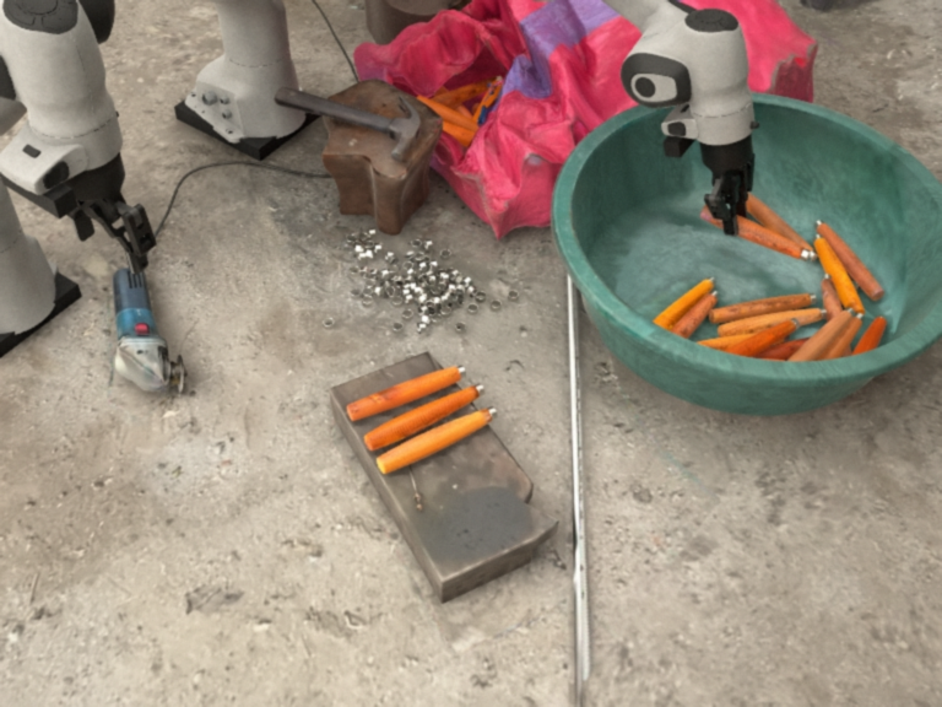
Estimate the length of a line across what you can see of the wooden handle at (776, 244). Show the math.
Actual size ≈ 11.5 cm
Opposite edges: (738, 225), (806, 259)
Apparent size = √((806 − 738)² + (259 − 225)²) = 76 px
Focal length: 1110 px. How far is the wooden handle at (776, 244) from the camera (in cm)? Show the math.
Depth = focal length × actual size / apparent size = 1110 × 11.5 / 76 = 168.0 cm
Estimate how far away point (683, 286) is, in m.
1.758
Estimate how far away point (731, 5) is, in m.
1.948
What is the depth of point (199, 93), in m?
1.990
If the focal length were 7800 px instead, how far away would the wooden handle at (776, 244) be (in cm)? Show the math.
Depth = focal length × actual size / apparent size = 7800 × 11.5 / 76 = 1180.3 cm
